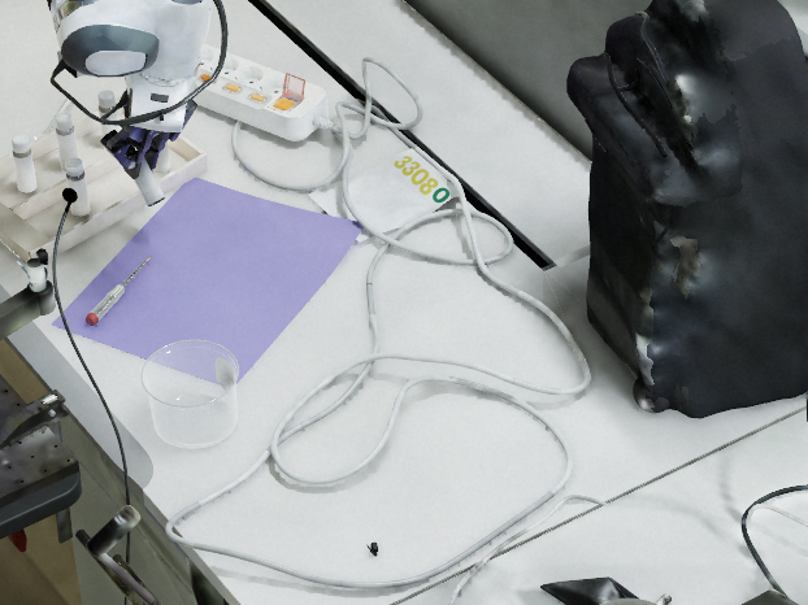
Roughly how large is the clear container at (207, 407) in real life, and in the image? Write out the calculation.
Actual size ≈ 13.0 cm
Edges: (189, 340), (189, 448)
Apparent size = 448 − 340 = 108 px
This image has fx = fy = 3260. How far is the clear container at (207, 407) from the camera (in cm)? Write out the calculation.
Depth = focal length × actual size / apparent size = 3260 × 13.0 / 108 = 392.4 cm
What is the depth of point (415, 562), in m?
3.566
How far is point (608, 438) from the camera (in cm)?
367.9
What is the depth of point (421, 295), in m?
3.893
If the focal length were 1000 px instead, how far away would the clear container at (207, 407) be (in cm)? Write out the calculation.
Depth = focal length × actual size / apparent size = 1000 × 13.0 / 108 = 120.4 cm
